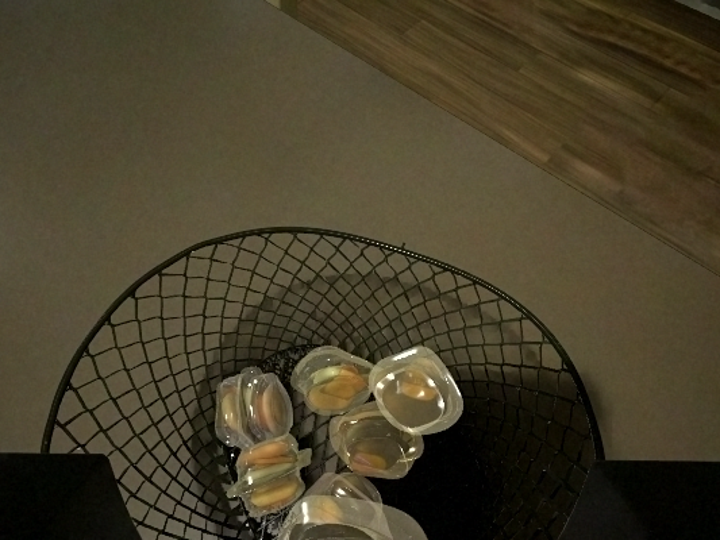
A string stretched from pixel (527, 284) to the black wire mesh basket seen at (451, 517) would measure 15.2cm.
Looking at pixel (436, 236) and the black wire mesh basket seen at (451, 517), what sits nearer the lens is the black wire mesh basket seen at (451, 517).
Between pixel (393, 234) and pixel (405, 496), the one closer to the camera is pixel (405, 496).
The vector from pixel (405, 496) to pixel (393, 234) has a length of 16.8cm.
